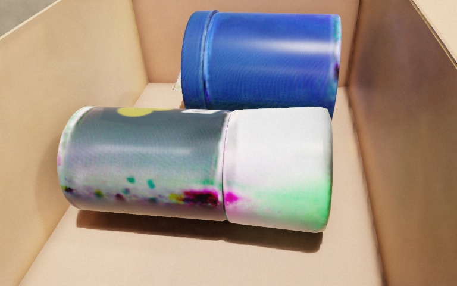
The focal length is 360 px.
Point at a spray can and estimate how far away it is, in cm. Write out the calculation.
Position in the image: (114, 148)
Opposite edges: (141, 214), (146, 107)
Size in the image = √((146 - 141)² + (214 - 107)²) = 107 px
Real size ≈ 6.0 cm
Distance = focal length · real size / size in the image = 360 · 6.0 / 107 = 20.2 cm
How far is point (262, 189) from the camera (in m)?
0.18
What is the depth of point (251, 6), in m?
0.31
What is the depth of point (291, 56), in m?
0.24
